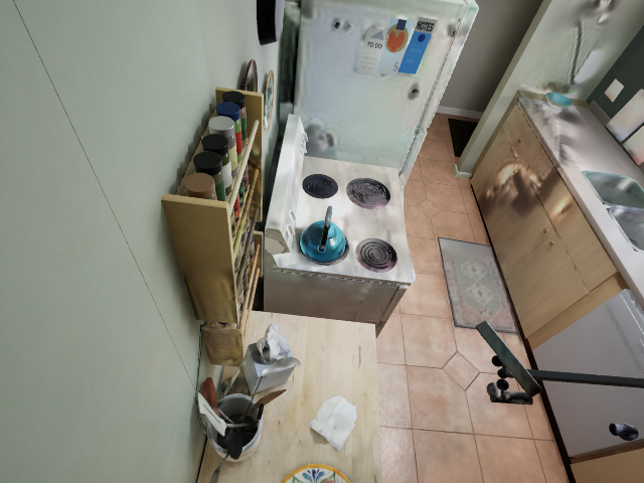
| depth reading for the white spatula at (218, 427) (feet) | 2.9 |
| the crumpled white napkin at (342, 413) distance from lens (feet) | 3.7 |
| the tissue at (274, 352) z distance from camera (feet) | 3.5 |
| the spice jar at (205, 191) z-depth (feet) | 1.7 |
| the spot at pixel (457, 451) depth from viewpoint (feet) | 6.4 |
| nearest to cam (the blue kettle at (318, 245)|the spot at pixel (484, 401)) | blue kettle at (318, 245) |
